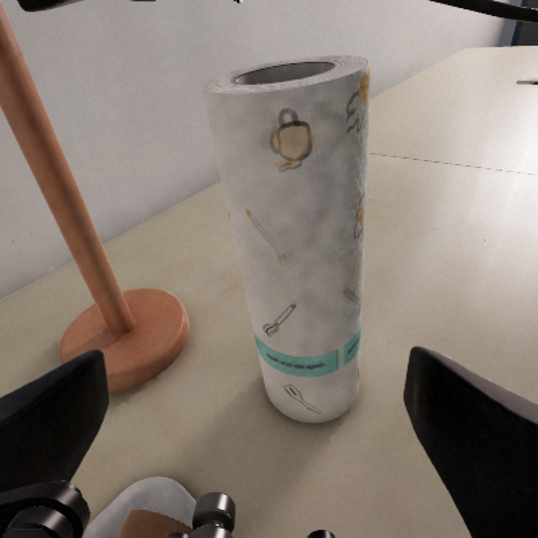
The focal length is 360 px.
<question>Alignment to the white paper towel roll at pixel (295,283), two components please: lateral and vertical. [centimetres] Count left and up as positive.</question>
<answer>[-2.2, 0.3]</answer>
<question>If I want the jaws centered on point (244,215) vertically in the wrist view, how far up or down do I go? [centimetres] Use signs: + is up.</question>
<answer>4.1</answer>
<question>Would the hand remain short of the brown wooden holder at pixel (144,326) following a 50 cm forward move along its axis?</question>
<answer>No.</answer>
